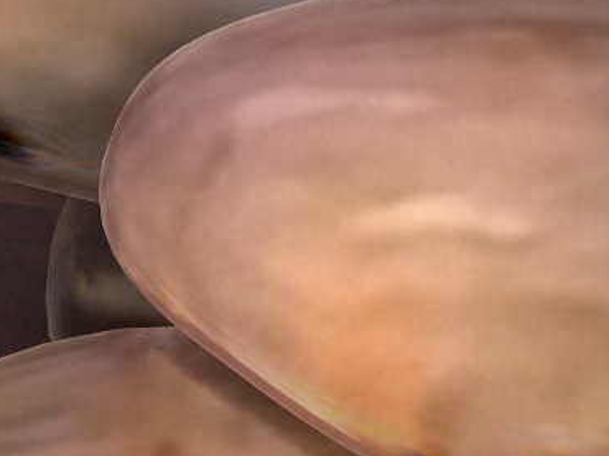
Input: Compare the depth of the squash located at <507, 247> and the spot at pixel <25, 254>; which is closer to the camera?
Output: squash located at <507, 247>
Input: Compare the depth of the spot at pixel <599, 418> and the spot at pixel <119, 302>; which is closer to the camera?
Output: spot at pixel <599, 418>
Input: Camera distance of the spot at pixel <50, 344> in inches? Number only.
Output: 38.3
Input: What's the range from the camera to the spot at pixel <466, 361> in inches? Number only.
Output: 34.8
